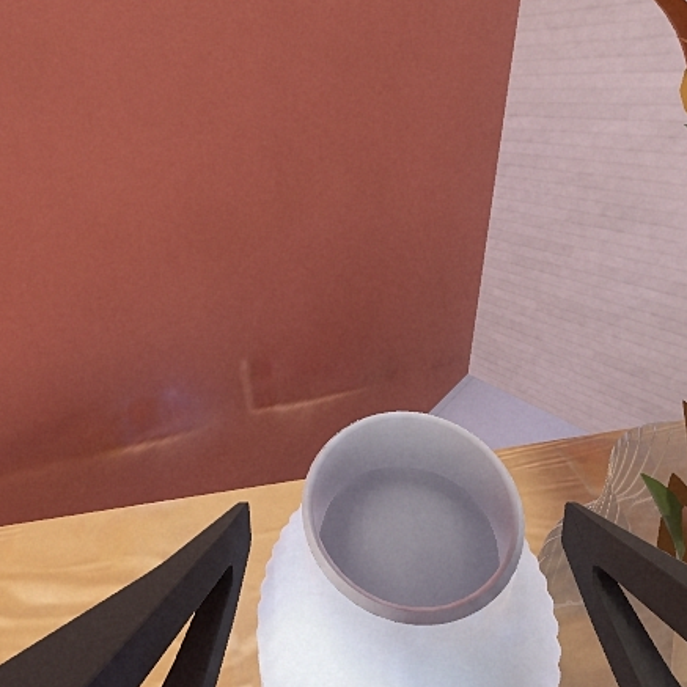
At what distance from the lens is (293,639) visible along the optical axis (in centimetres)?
11.9

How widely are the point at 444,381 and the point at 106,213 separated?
4.091ft

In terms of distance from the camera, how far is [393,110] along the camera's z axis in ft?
2.390

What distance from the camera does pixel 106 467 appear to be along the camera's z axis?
634mm

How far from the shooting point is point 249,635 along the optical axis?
12.20 inches

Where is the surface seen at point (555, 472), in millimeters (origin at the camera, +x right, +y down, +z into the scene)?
(211, 121, 393)

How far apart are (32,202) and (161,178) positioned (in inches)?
5.44

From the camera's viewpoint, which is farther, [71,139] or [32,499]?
[32,499]

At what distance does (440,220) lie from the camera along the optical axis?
102.6 cm

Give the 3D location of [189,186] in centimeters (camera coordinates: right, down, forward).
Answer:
(-21.4, -22.6, 52.5)

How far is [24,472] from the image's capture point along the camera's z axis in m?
0.555

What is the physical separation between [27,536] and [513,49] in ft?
4.510

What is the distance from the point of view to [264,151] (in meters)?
0.577

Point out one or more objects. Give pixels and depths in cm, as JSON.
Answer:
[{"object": "white ribbed vase", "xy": [359, 646], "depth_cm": 10.2}]

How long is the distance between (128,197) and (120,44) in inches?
6.73

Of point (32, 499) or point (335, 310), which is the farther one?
point (335, 310)

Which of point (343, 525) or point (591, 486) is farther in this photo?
point (591, 486)

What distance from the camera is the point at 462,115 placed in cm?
90.3
